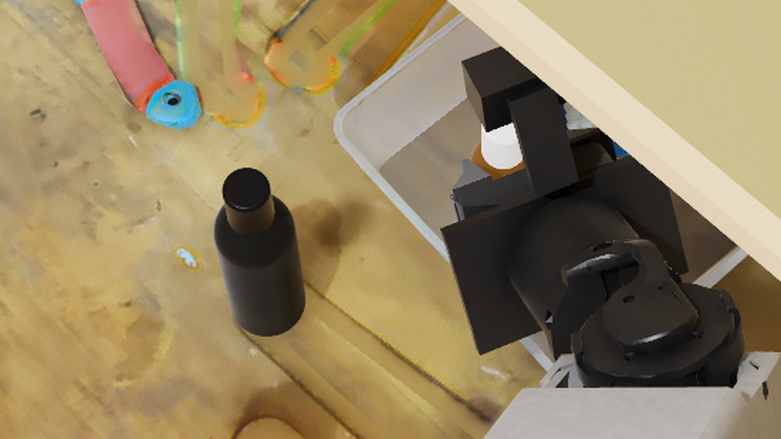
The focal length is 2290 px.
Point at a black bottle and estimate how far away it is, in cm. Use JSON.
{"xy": [269, 263], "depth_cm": 102.5}
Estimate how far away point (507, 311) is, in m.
1.008
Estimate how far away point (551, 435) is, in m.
0.822
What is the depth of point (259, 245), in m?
1.016
